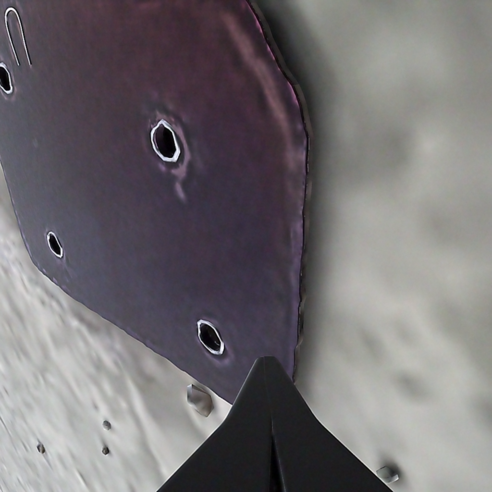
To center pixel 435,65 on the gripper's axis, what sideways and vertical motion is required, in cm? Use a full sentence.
The sideways and vertical offset from the gripper's axis to pixel 435,65 is 3.5 cm to the right and 6.7 cm up.
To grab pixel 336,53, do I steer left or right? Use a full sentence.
To center on pixel 336,53, the arm must translate right.
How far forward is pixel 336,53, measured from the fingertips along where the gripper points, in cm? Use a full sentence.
The approach depth from the fingertips to pixel 336,53 is about 3.9 cm.
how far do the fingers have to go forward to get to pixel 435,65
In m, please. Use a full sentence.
Pixel 435,65 lies ahead of the gripper tips, along the gripper axis, by 0.022 m.
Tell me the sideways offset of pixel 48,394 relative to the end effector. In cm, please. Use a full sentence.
Relative to the jaws, the side-to-side position of pixel 48,394 is 17.3 cm to the left.
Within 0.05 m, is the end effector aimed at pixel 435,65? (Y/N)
N
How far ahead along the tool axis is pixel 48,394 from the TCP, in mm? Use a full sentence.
In the gripper's forward direction, the gap from the tips to pixel 48,394 measures 215 mm.
